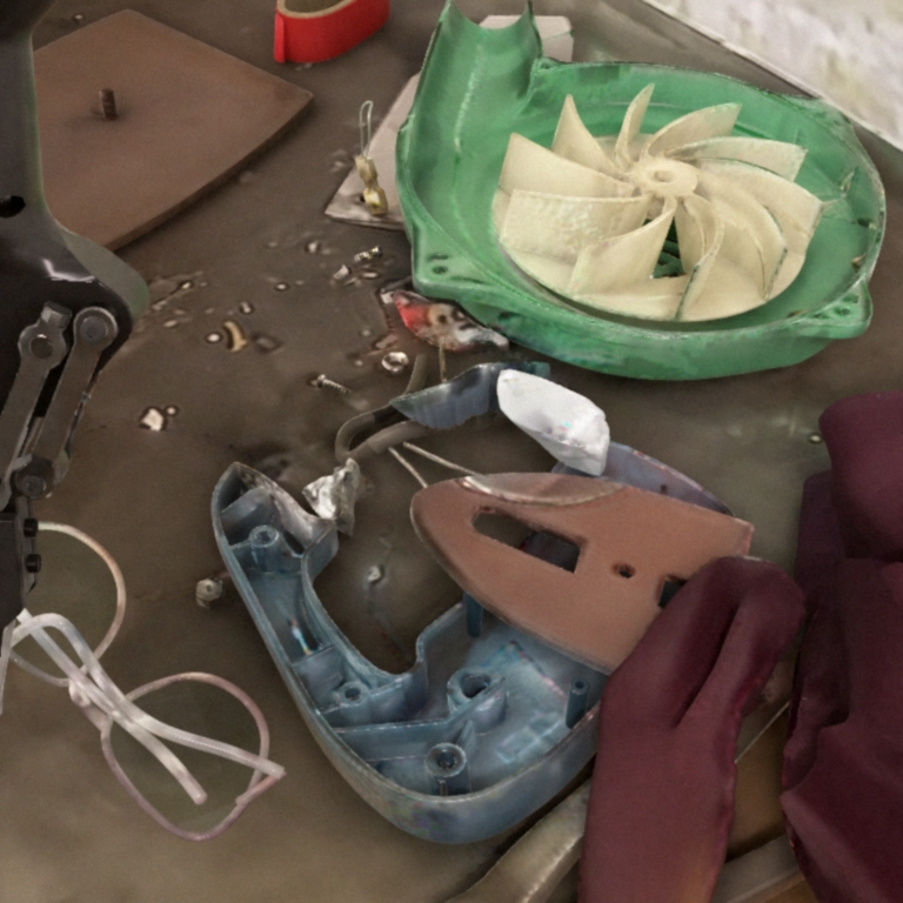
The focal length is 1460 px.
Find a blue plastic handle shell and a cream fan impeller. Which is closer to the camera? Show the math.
Blue plastic handle shell: at (430, 728), depth ≈ 44.6 cm
Cream fan impeller: at (601, 245), depth ≈ 53.5 cm
Depths: 44.6 < 53.5
Answer: blue plastic handle shell
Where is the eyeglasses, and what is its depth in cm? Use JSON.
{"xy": [218, 750], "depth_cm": 41.8}
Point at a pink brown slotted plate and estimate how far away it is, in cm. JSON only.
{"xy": [621, 526], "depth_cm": 48.2}
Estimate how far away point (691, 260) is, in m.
0.575
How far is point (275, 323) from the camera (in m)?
0.594
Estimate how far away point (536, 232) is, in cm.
56.5
